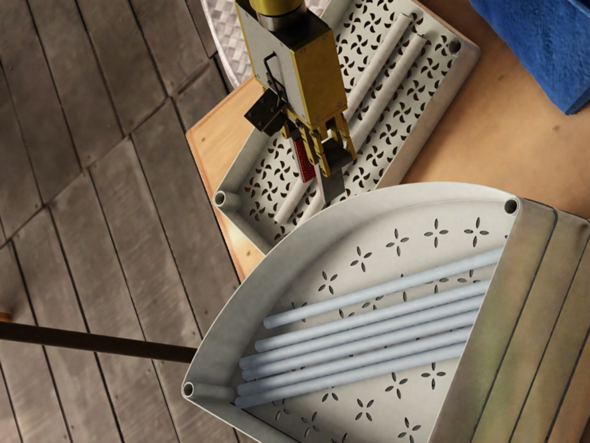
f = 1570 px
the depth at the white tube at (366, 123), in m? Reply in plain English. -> 1.46 m, roughly.
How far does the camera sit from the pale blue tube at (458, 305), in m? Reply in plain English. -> Roughly 1.18 m.
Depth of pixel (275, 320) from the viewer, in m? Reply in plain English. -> About 1.30 m.
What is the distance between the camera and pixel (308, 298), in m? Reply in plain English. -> It's roughly 1.30 m from the lens.
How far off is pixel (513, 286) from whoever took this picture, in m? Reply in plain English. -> It's about 1.14 m away.
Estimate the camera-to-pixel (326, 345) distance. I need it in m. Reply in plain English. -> 1.27 m from the camera.
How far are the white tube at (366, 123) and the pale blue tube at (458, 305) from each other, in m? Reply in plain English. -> Looks like 0.33 m.
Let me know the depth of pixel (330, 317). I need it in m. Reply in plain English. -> Its depth is about 1.28 m.
